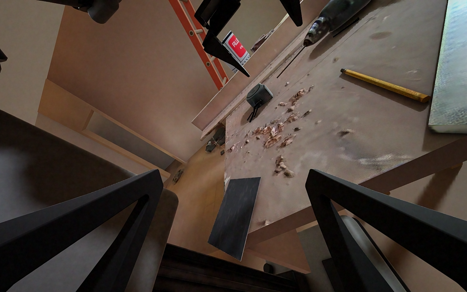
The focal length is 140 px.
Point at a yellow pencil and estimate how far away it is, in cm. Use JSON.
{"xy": [388, 87], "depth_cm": 18.5}
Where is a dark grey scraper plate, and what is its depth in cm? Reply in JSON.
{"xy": [234, 236], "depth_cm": 23.1}
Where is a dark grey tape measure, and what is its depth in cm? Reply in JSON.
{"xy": [260, 92], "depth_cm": 41.3}
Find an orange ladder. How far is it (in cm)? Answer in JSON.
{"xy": [181, 18], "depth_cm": 108.5}
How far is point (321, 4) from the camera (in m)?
0.49
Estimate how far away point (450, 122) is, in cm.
12.2
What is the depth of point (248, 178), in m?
0.29
